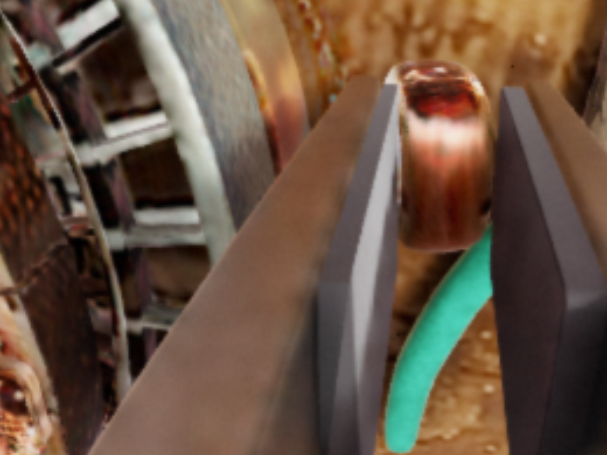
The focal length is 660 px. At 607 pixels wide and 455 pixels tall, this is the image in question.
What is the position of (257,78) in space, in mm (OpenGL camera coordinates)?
(-7, 23, -100)

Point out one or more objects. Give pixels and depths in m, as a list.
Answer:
- copper winding (430, 115): 0.084 m

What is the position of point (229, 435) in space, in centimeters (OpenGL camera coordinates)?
(-0.4, -0.9, -2.9)

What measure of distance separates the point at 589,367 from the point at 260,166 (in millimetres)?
65

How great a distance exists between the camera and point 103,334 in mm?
109

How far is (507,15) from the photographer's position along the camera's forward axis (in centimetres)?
11.0

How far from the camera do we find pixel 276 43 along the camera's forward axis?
11.1 cm

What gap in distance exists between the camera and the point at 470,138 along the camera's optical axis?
3.32 inches

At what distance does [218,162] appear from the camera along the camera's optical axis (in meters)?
0.082

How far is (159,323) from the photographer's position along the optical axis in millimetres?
94

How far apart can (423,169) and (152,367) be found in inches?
2.32

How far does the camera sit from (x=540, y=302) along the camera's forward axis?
0.157 feet

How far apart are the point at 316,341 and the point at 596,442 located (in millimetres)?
20

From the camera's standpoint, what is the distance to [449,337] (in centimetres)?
12.8
